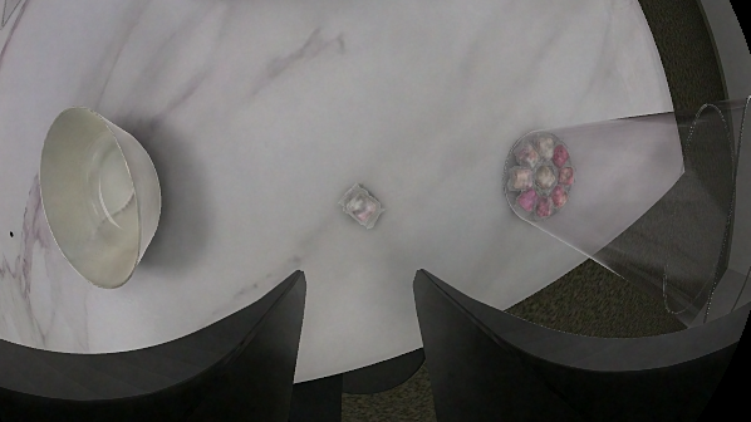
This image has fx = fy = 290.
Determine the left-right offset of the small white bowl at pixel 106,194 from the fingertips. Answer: left by 20.1 centimetres
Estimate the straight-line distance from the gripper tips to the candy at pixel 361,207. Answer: 6.4 centimetres
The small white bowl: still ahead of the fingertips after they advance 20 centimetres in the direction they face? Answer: nope
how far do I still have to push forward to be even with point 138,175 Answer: 4.7 centimetres
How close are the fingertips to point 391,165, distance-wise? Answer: 8.4 centimetres
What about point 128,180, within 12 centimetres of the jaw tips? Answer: nope
